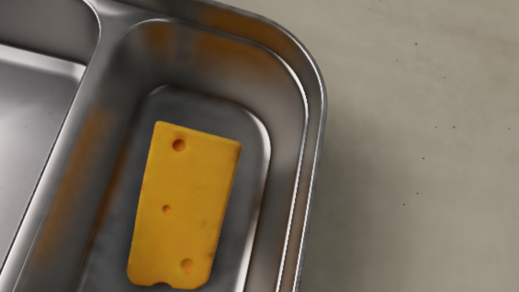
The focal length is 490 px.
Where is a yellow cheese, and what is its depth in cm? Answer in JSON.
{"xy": [189, 244], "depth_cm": 20.3}
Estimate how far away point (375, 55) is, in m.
0.289
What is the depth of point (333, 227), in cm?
24.1
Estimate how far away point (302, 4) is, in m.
0.290
